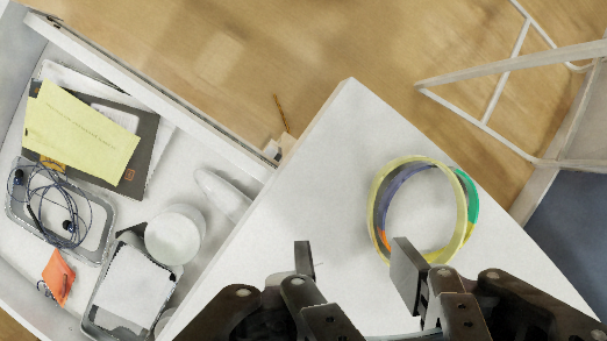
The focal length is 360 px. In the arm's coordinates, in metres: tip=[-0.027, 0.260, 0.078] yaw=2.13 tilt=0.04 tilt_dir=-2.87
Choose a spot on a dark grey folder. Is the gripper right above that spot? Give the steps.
Dark grey folder: pixel (129, 185)
Spot straight below the gripper: (334, 226)
Gap right in the image ≈ -0.185 m
Gap up in the image ≈ 0.002 m
Image right, in the arm's axes = (cos(yaw), sin(yaw)) = (cos(2.13), sin(2.13)) = (-0.531, 0.848)
Image up, in the arm's axes = (-sin(yaw), cos(yaw)) = (-0.848, -0.531)
Move = gap right × image right + gap up × image up = -0.185 × (-0.531, 0.848) + 0.002 × (-0.848, -0.531) = (0.097, -0.158) m
New position = tip + move = (-0.027, 0.260) + (0.097, -0.158) = (0.070, 0.102) m
Distance to move = √(0.097² + (-0.158)²) = 0.185 m
Lined up (within 0.02 m)? 0.185 ≥ 0.02, so no
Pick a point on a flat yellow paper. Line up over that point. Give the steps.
Flat yellow paper: pixel (64, 112)
Spot straight below the gripper: (334, 226)
Gap right in the image ≈ -0.249 m
Gap up in the image ≈ 0.084 m
Image right, in the arm's axes = (cos(yaw), sin(yaw)) = (cos(2.13), sin(2.13)) = (-0.531, 0.848)
Image up, in the arm's axes = (-sin(yaw), cos(yaw)) = (-0.848, -0.531)
Move = gap right × image right + gap up × image up = -0.249 × (-0.531, 0.848) + 0.084 × (-0.848, -0.531) = (0.061, -0.256) m
New position = tip + move = (-0.027, 0.260) + (0.061, -0.256) = (0.034, 0.004) m
Distance to move = √(0.061² + (-0.256)²) = 0.263 m
Already lined up (within 0.02 m)? 0.263 ≥ 0.02, so no
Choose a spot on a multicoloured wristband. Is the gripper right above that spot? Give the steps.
Multicoloured wristband: pixel (404, 177)
Spot straight below the gripper: (334, 226)
Gap right in the image ≈ 0.038 m
Gap up in the image ≈ 0.031 m
Image right, in the arm's axes = (cos(yaw), sin(yaw)) = (cos(2.13), sin(2.13)) = (-0.531, 0.848)
Image up, in the arm's axes = (-sin(yaw), cos(yaw)) = (-0.848, -0.531)
Move = gap right × image right + gap up × image up = 0.038 × (-0.531, 0.848) + 0.031 × (-0.848, -0.531) = (-0.046, 0.016) m
New position = tip + move = (-0.027, 0.260) + (-0.046, 0.016) = (-0.073, 0.276) m
Distance to move = √((-0.046)² + 0.016²) = 0.049 m
Lined up (within 0.02 m)? 0.049 ≥ 0.02, so no
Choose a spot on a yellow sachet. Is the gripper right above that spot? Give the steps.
Yellow sachet: pixel (38, 143)
Spot straight below the gripper: (334, 226)
Gap right in the image ≈ -0.292 m
Gap up in the image ≈ 0.054 m
Image right, in the arm's axes = (cos(yaw), sin(yaw)) = (cos(2.13), sin(2.13)) = (-0.531, 0.848)
Image up, in the arm's axes = (-sin(yaw), cos(yaw)) = (-0.848, -0.531)
Move = gap right × image right + gap up × image up = -0.292 × (-0.531, 0.848) + 0.054 × (-0.848, -0.531) = (0.109, -0.276) m
New position = tip + move = (-0.027, 0.260) + (0.109, -0.276) = (0.082, -0.016) m
Distance to move = √(0.109² + (-0.276)²) = 0.297 m
Lined up (within 0.02 m)? 0.297 ≥ 0.02, so no
